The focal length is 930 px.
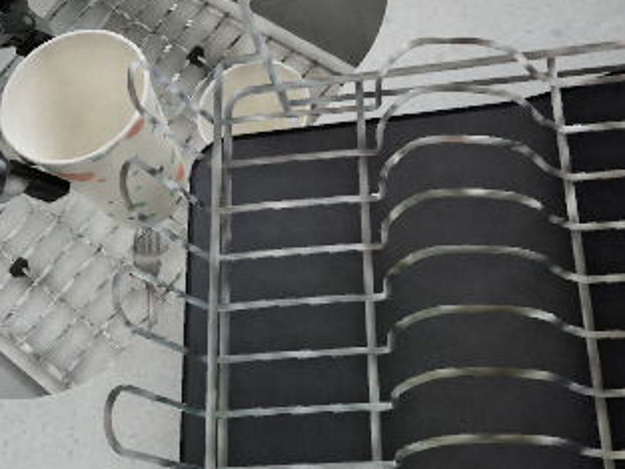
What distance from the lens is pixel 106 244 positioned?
2.756 feet

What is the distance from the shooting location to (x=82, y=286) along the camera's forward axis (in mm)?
827

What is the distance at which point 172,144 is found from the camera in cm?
55.2

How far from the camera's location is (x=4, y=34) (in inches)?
19.74

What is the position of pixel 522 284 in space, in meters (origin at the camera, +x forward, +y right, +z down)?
(0.439, 0.099, 0.023)

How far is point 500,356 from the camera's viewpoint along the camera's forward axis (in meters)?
0.429

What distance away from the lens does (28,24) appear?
512 millimetres

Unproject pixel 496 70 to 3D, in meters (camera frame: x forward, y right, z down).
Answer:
(0.555, 0.109, -0.098)

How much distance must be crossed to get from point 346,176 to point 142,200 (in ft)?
0.448

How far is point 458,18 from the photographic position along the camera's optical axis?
0.574m

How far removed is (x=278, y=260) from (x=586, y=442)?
0.554 feet

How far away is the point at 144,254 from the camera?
79.0 cm

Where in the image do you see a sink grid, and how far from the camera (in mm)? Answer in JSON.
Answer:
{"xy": [20, 266], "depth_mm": 821}

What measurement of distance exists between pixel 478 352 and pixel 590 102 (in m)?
0.134
